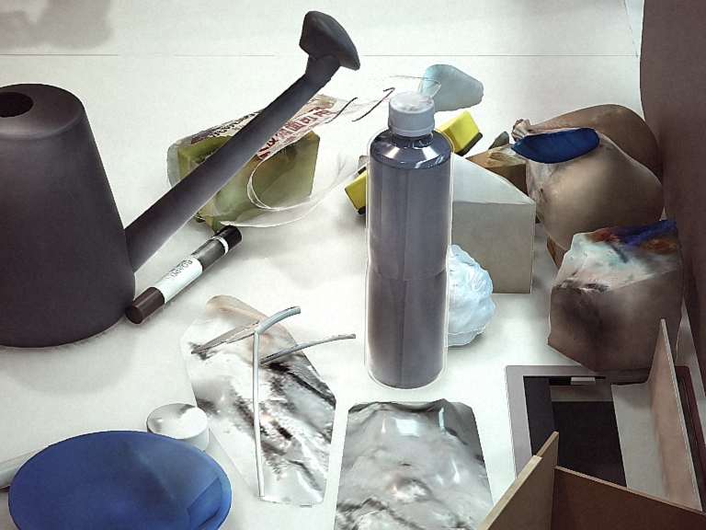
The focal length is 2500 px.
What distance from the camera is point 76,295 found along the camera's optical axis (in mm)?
1883

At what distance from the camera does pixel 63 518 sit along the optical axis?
5.641ft

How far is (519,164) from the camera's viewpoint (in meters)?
2.020

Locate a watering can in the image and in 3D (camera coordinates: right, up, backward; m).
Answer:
[42,261], at (-0.231, 0.002, -1.863)

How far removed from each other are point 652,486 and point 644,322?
14.5 cm

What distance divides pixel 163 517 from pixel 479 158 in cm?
46.6

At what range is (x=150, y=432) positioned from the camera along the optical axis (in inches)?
69.99

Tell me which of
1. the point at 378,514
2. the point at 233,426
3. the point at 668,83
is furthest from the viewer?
the point at 668,83

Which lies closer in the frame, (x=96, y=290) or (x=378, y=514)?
(x=378, y=514)

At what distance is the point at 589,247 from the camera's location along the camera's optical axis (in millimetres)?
1881

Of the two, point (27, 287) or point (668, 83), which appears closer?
point (27, 287)

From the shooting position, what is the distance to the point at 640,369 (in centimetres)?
187.8

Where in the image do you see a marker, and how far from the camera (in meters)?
(137, 316), 1.918 meters

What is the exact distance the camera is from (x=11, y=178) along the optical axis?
1837mm

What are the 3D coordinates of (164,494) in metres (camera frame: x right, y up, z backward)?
(-0.132, -0.160, -1.743)

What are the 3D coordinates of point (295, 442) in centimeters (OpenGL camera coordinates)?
(-4.1, -12.6, -178.5)

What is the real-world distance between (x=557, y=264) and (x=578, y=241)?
0.340 ft

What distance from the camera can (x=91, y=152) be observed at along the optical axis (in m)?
1.867

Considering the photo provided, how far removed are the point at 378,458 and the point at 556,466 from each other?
0.813ft
